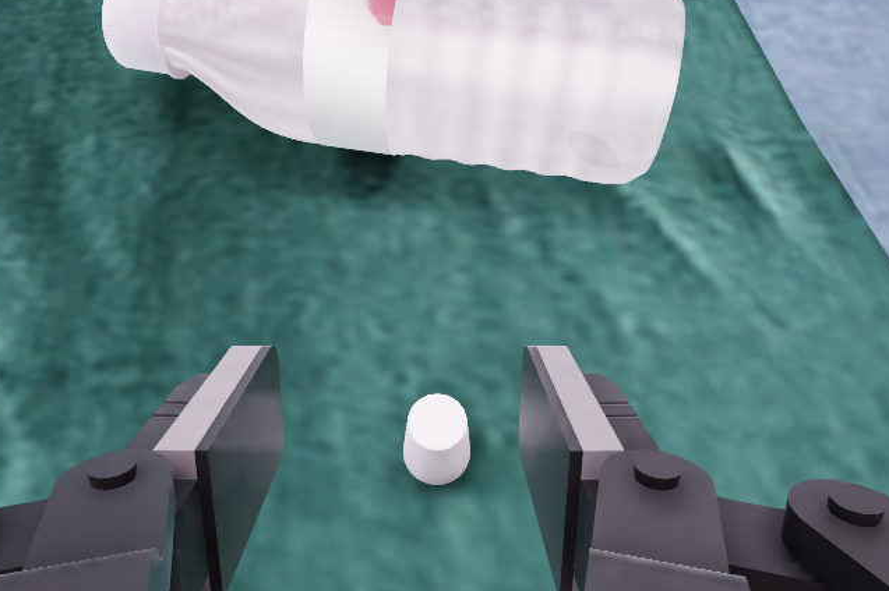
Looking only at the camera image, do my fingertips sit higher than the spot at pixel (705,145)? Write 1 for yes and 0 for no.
0

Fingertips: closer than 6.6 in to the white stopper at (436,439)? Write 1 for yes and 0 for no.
1

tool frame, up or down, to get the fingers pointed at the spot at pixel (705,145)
up

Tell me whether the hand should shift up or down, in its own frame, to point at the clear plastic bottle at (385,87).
up

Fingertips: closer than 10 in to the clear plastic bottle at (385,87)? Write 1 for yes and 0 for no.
1

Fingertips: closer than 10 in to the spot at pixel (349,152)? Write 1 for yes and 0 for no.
1

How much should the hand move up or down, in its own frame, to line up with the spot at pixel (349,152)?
up by 1.0 in

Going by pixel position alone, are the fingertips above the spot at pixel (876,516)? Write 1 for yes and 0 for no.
1

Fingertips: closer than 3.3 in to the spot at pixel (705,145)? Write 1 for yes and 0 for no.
0

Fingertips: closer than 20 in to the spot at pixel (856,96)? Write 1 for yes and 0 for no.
1

